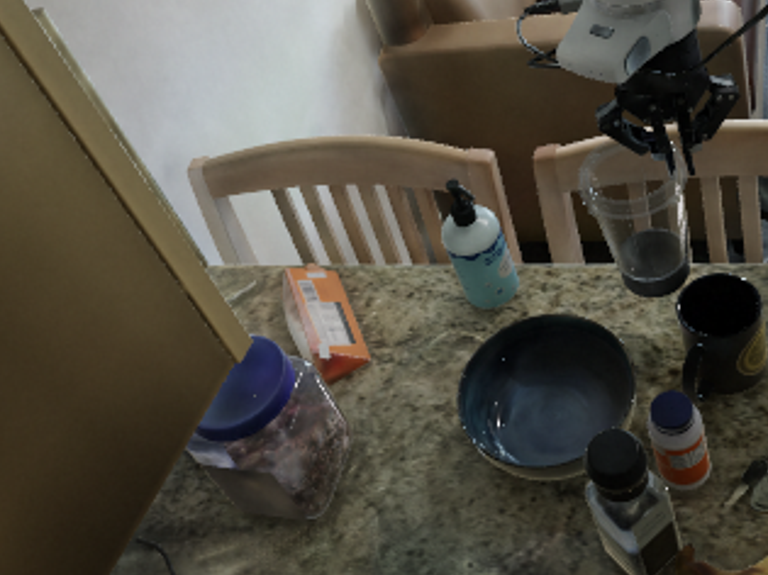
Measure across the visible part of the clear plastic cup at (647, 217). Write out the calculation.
Physical span ≈ 8.6 cm
Edge pixels: (597, 219), (684, 216)
Span in pixels = √((684 - 597)² + (219 - 216)²) = 87 px
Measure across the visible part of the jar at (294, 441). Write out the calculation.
Physical span ≈ 15.0 cm
Edge pixels: (228, 499), (338, 404)
Span in pixels = √((338 - 228)² + (499 - 404)²) = 145 px
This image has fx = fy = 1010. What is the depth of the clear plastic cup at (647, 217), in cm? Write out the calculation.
Depth = focal length · physical span / span in pixels = 1010 · 8.6 / 87 = 99.8 cm
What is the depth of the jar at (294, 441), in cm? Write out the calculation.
Depth = focal length · physical span / span in pixels = 1010 · 15.0 / 145 = 104.5 cm
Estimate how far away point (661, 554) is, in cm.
90.5
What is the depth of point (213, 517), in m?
1.099
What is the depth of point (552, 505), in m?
1.000
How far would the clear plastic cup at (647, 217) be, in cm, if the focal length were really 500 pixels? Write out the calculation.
Depth = focal length · physical span / span in pixels = 500 · 8.6 / 87 = 49.4 cm
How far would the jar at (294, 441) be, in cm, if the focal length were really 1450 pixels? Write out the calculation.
Depth = focal length · physical span / span in pixels = 1450 · 15.0 / 145 = 150.0 cm
